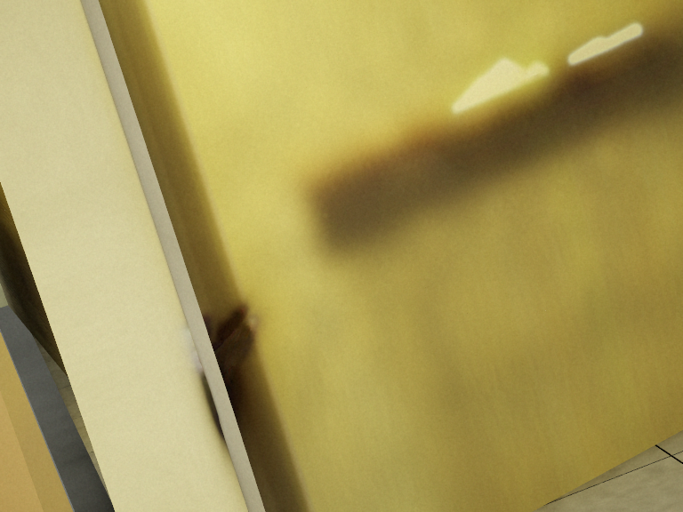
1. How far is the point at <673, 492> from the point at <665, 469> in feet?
0.5
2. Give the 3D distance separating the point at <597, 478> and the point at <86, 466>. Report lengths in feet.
5.9
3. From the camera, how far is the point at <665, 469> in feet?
15.2
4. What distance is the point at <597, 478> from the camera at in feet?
15.4
